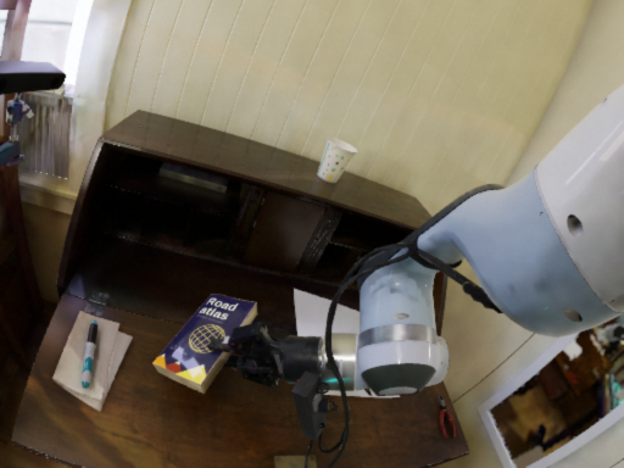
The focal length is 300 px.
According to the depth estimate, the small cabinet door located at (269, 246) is 80.2cm from the camera.
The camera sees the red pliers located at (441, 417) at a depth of 61.6cm.
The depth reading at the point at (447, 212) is 25.3cm.
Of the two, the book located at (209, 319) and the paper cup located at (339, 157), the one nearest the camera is the book.
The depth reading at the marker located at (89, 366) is 39.0cm.
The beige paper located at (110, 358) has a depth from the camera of 43.6cm.
